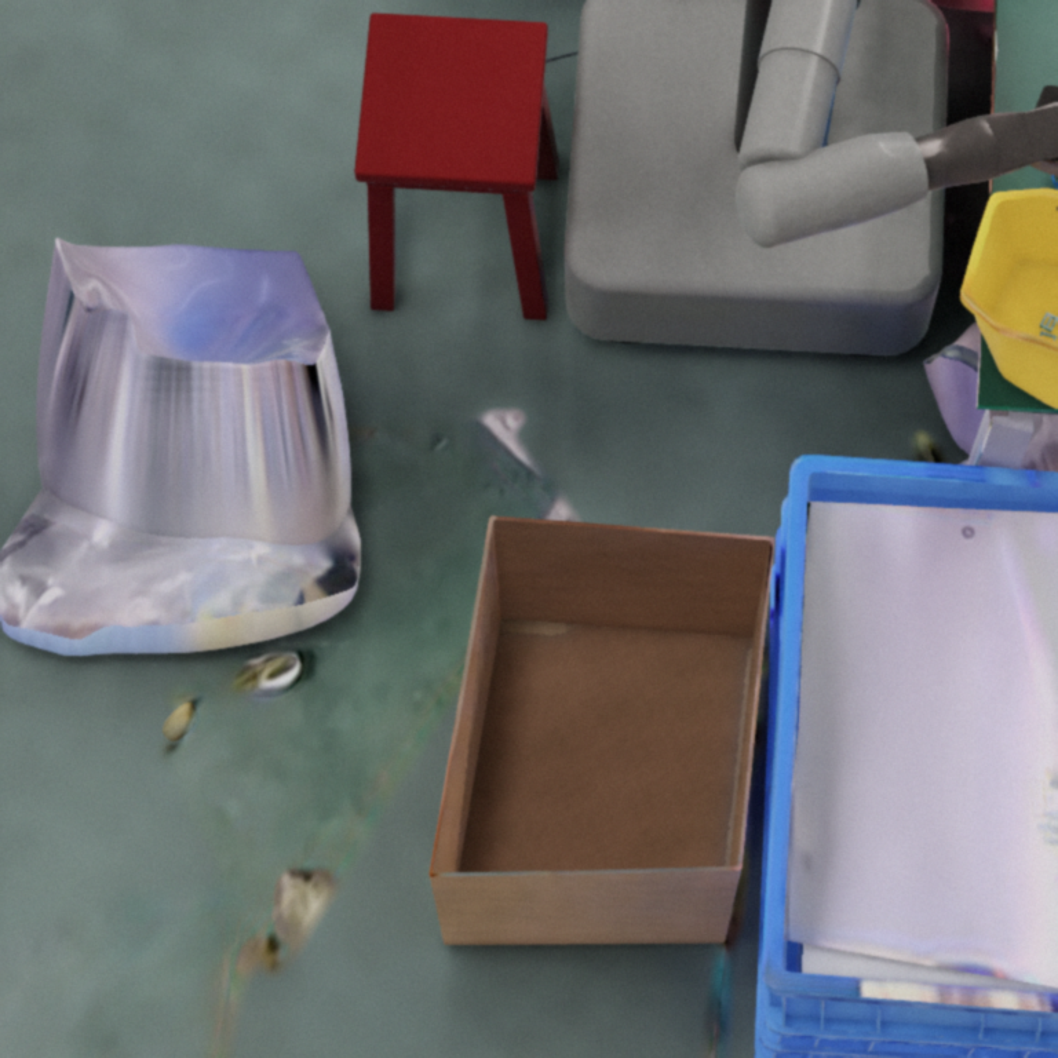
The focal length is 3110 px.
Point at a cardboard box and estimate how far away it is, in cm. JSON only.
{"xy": [554, 769], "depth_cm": 429.2}
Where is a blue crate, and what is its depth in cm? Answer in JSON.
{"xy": [791, 1036], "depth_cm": 380.4}
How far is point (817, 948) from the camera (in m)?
3.70
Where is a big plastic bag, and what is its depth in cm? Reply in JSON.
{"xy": [210, 353], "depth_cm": 414.4}
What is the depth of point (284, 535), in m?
4.22
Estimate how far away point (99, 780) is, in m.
4.31
